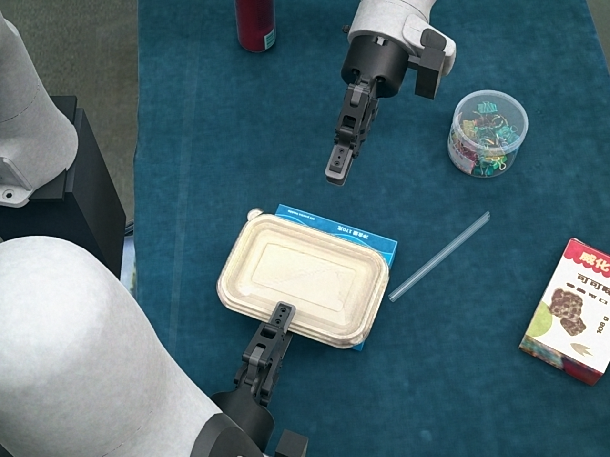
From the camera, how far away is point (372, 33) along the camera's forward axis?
99.8 cm

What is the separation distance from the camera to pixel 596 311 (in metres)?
1.027

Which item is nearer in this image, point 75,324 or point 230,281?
point 75,324

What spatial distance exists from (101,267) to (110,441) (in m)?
0.102

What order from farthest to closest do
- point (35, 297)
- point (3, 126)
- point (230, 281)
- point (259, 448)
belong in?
point (3, 126) > point (230, 281) > point (259, 448) > point (35, 297)

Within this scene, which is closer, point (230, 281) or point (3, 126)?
point (230, 281)

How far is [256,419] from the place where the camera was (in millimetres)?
846

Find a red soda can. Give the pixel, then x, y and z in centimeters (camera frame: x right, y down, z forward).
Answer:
(259, 20), at (-6.5, -29.5, 120.2)

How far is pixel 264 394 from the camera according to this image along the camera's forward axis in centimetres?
88.3

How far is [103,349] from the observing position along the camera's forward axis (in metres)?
0.438

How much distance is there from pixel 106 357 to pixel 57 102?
854 mm

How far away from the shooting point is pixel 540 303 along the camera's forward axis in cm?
103.2

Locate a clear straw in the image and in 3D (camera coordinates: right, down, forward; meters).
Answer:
(459, 241), at (0.203, 0.017, 1.113)

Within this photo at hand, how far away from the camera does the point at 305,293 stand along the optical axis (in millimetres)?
968

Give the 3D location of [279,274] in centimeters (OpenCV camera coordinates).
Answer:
(-2.9, 5.3, 97.9)

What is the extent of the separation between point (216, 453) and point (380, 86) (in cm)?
58.4

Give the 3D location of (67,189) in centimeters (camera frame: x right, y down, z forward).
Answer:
(-32.6, -5.4, 116.4)

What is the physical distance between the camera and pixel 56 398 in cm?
43.1

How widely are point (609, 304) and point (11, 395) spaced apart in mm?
798
